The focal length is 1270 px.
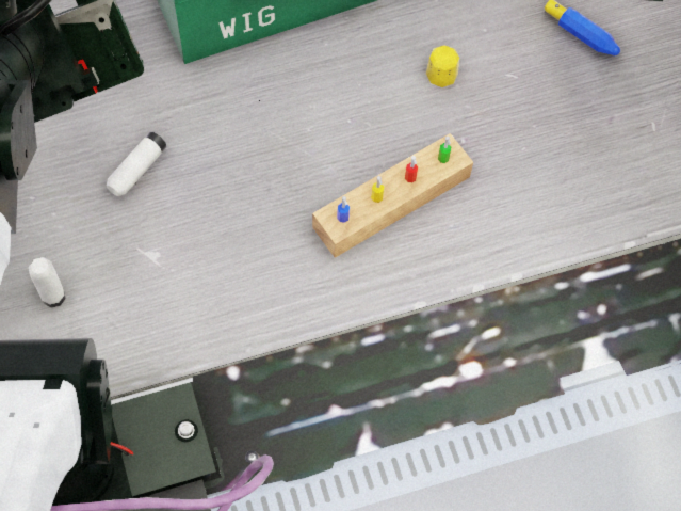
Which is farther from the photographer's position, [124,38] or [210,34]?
[210,34]

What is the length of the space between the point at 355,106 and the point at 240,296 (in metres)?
0.195

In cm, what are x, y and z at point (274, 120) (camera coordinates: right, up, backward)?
(-5.5, 11.2, -105.3)

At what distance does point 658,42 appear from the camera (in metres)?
1.093

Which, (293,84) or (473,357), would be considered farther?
(293,84)

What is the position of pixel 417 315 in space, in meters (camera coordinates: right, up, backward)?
(0.059, -0.046, -0.979)

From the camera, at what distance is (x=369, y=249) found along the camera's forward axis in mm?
1004

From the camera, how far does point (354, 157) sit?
40.92 inches

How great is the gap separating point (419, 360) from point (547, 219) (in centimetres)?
16.1

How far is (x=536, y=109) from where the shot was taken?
106.2cm

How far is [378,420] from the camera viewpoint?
93.9 centimetres

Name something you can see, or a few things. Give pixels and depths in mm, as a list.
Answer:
- yellow faceted cylinder (444, 76): 1055 mm
- white cylinder (50, 294): 957 mm
- blue tapered cylinder (554, 9): 1089 mm

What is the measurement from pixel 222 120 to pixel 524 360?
12.49 inches

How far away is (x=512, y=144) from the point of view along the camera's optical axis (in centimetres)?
104.7

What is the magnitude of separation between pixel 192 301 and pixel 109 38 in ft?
0.953

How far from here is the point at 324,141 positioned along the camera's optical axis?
104.5cm

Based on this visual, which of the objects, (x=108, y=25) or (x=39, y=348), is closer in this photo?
(x=108, y=25)

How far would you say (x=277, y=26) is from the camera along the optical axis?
3.540 feet
